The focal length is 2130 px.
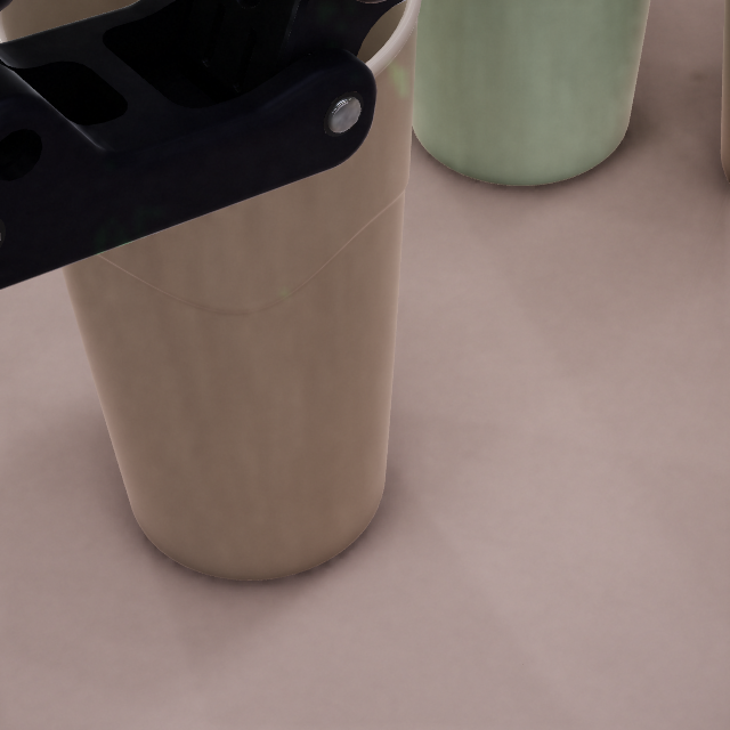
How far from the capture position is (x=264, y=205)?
1.401ft

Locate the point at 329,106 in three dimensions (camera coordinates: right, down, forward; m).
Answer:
(-0.004, -0.029, 0.239)

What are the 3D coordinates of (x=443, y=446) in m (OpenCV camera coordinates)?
(0.021, 0.021, 0.561)

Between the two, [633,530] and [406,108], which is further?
[633,530]

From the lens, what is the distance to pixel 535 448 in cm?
56.0

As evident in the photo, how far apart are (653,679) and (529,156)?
0.174 meters

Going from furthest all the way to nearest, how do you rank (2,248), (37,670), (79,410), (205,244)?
(79,410) → (37,670) → (205,244) → (2,248)

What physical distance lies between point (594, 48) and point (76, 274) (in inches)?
7.51

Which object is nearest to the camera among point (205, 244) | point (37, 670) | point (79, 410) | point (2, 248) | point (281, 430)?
point (2, 248)

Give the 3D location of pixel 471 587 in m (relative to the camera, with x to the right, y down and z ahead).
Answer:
(0.026, 0.055, 0.530)

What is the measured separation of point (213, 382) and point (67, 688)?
9.4 centimetres

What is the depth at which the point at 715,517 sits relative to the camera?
1.780 ft

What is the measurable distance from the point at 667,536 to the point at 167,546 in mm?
126

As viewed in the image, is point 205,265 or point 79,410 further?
point 79,410

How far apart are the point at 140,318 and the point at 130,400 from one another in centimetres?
3.5

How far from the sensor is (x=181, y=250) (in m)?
0.435

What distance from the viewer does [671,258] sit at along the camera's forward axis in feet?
1.989

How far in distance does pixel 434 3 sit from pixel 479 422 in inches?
4.58

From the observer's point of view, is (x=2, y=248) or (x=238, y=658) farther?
(x=238, y=658)

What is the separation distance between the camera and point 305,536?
52.1 cm

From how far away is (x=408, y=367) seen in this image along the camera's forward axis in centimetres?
58.1

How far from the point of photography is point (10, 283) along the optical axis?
0.222 metres

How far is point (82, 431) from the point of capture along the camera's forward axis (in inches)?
22.40
